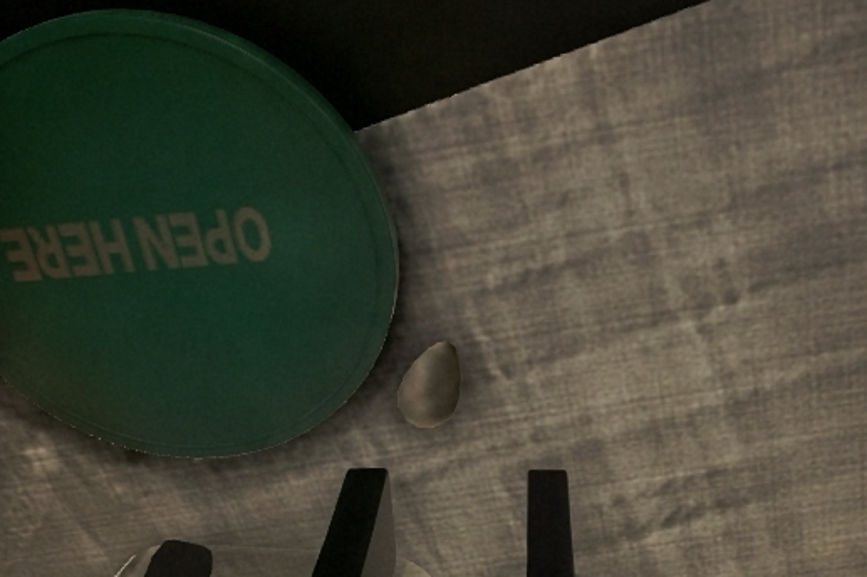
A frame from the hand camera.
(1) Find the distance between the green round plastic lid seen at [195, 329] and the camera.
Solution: The depth is 18.7 cm.
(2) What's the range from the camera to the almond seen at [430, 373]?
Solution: That's 18.9 cm.
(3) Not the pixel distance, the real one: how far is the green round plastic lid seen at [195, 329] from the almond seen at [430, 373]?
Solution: It's about 4.6 cm.
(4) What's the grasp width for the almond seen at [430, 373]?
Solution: The almond seen at [430, 373]: about 1.2 cm.
